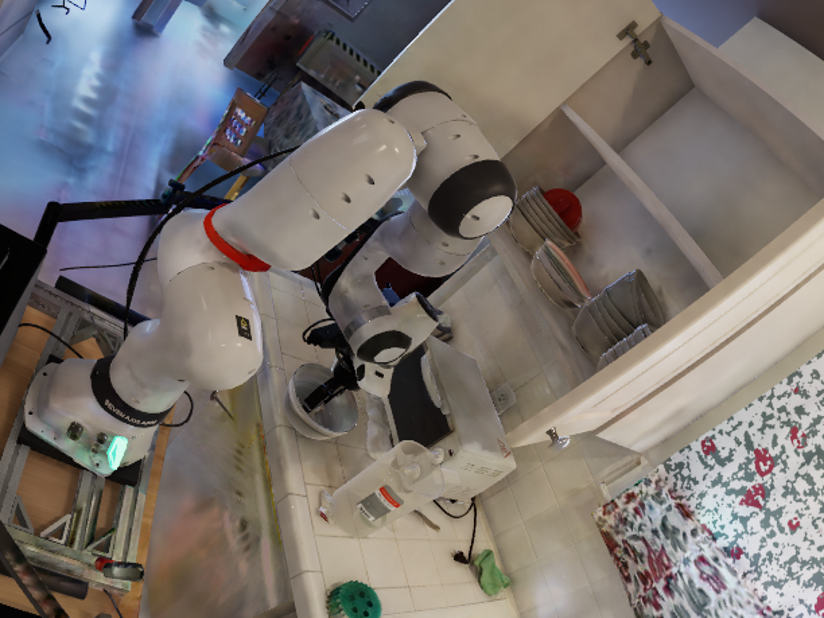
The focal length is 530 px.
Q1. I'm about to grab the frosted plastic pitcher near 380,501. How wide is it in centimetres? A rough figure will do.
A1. Approximately 12 cm.

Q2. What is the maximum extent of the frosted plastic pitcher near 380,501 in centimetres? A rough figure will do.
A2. Approximately 23 cm.

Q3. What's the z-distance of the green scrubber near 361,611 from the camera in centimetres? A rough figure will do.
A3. Approximately 89 cm.

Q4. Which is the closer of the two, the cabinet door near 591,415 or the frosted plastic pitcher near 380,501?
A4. The cabinet door.

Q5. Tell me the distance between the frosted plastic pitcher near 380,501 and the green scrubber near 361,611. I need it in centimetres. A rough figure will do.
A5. Approximately 21 cm.

